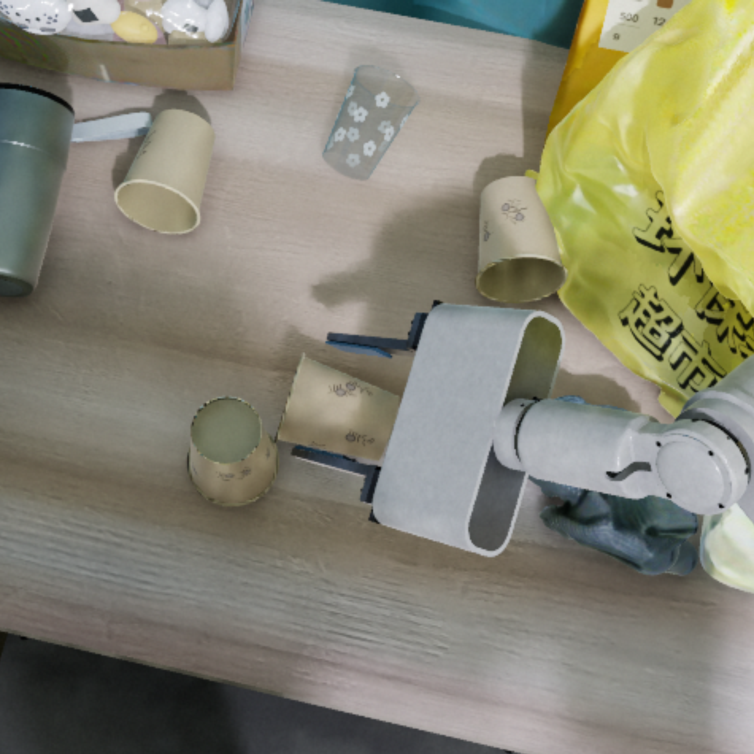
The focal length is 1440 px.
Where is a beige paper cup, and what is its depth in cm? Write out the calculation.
Location: (343, 402)
Edges: (287, 396), (390, 429)
Size in pixels = sqrt((390 - 287)^2 + (429 - 396)^2) = 108 px
Actual size: about 8.2 cm
Distance from the camera = focal length * actual size / size in pixels = 1440 * 8.2 / 108 = 109.3 cm
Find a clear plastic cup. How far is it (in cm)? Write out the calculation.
Location: (365, 102)
Edges: (332, 168), (395, 73)
Size in pixels = sqrt((395 - 332)^2 + (168 - 73)^2) = 114 px
Actual size: about 9.4 cm
Distance from the camera = focal length * actual size / size in pixels = 1440 * 9.4 / 114 = 118.7 cm
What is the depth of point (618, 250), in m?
1.123
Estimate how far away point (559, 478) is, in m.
0.895
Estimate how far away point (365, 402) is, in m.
1.097
